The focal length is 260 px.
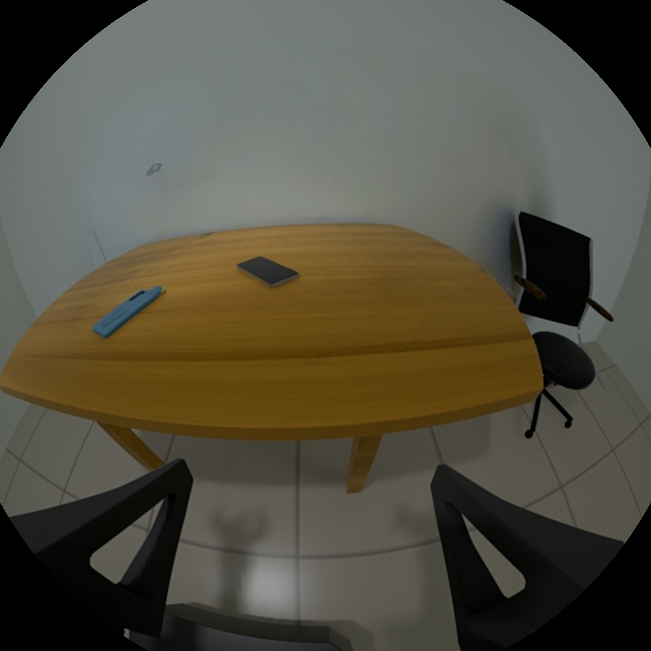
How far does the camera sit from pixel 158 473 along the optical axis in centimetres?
6.5

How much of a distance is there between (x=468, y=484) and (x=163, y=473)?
0.103 metres

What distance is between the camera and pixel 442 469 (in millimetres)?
77

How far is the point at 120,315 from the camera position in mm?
410

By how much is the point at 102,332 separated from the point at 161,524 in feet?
1.602

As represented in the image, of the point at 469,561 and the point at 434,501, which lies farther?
the point at 434,501

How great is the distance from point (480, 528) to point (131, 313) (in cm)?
58.5

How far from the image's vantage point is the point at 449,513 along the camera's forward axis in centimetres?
6.7

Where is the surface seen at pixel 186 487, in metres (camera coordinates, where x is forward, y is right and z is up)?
(0.078, -0.056, -0.066)

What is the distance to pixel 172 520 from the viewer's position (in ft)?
0.206

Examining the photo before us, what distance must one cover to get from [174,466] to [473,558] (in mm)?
113

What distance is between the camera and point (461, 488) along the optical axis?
6.2 cm

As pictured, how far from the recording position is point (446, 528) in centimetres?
6.4

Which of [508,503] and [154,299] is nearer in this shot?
[508,503]

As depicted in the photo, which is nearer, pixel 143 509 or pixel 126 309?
pixel 143 509

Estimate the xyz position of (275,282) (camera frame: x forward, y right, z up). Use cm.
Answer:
(49.8, -10.0, 8.6)

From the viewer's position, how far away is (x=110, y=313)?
419 millimetres
